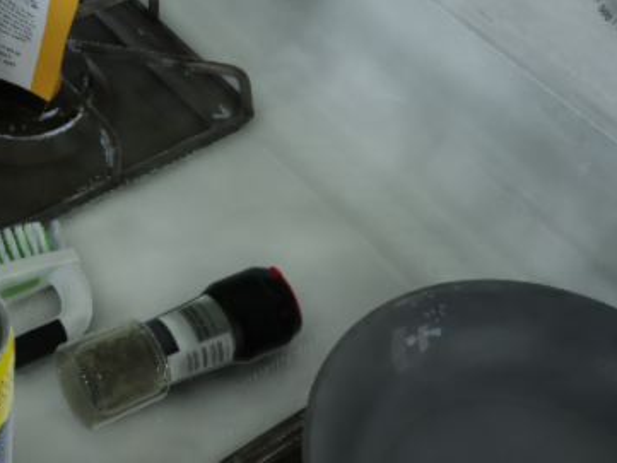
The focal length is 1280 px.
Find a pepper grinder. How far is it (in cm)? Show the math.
Location: (216, 337)
Edge pixels: (63, 393), (295, 294)
Span in the image = √((295 − 63)² + (393 − 294)²) = 252 px
True span ≈ 12.3 cm
Depth = focal length × true span ÷ span in the image = 1280 × 12.3 ÷ 252 = 62.5 cm
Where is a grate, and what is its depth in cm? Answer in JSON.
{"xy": [226, 87], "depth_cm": 78.7}
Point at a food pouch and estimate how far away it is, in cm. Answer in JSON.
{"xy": [0, 41], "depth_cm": 69.5}
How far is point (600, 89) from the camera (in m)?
0.595
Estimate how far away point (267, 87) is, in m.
0.801
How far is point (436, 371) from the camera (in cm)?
59.4
